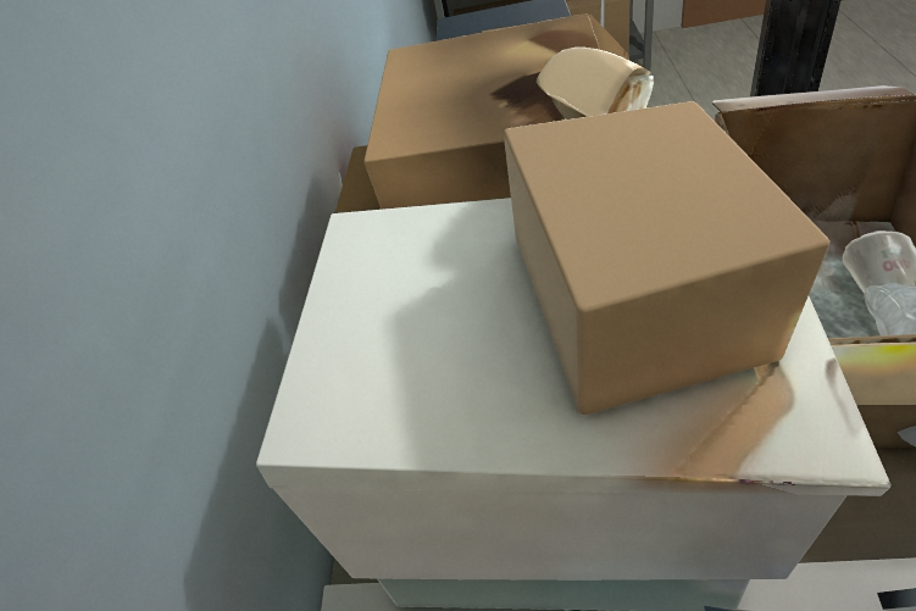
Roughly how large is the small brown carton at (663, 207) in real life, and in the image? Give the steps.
True span ≈ 19.8 cm
Edges: (636, 109), (711, 379)
Span in the image = √((711 - 636)² + (379 - 109)²) = 280 px
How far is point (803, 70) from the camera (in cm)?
148.1
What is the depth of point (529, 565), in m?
0.54
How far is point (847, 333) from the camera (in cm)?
85.8
